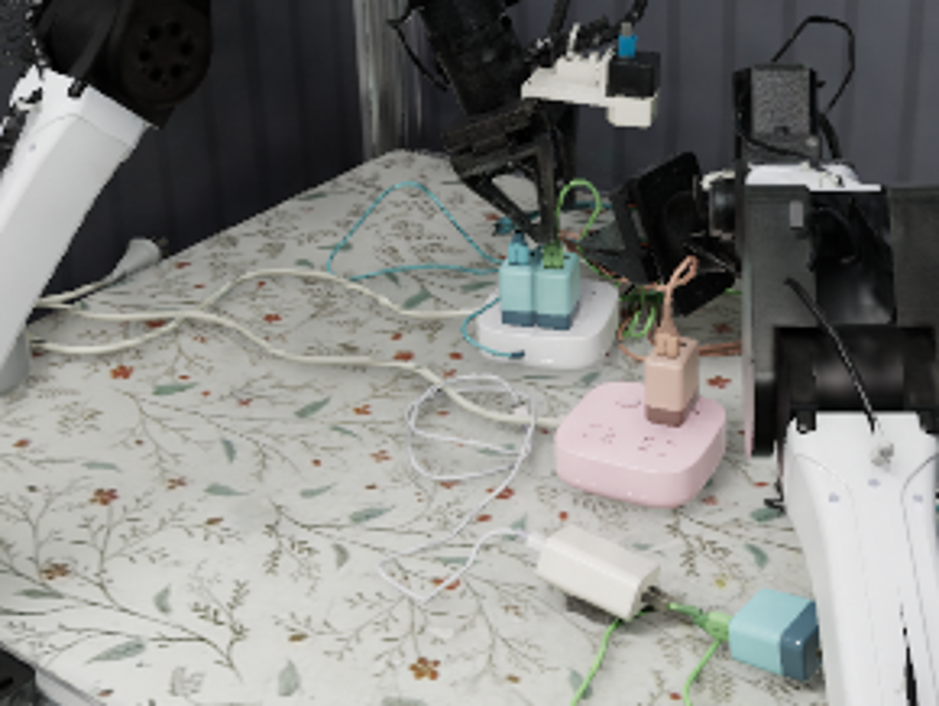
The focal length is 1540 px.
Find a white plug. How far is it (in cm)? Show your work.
Position in the image: (610, 581)
Endpoints: (514, 532), (670, 605)
Apparent span = √((670 − 514)² + (605 − 532)²) = 172 px
Actual span ≈ 9.9 cm
Distance = focal length × actual span ÷ apparent span = 1540 × 9.9 ÷ 172 = 88.6 cm
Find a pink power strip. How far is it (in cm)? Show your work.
Position in the image: (681, 461)
Endpoints: (556, 426), (718, 461)
Apparent span = √((718 − 556)² + (461 − 426)²) = 166 px
Actual span ≈ 10.6 cm
Distance = focal length × actual span ÷ apparent span = 1540 × 10.6 ÷ 166 = 98.3 cm
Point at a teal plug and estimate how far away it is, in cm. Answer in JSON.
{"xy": [555, 312], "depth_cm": 112.0}
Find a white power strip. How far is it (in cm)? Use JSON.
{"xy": [603, 296], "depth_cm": 117.8}
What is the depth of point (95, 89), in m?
0.838
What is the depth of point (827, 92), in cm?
131.6
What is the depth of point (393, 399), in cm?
110.6
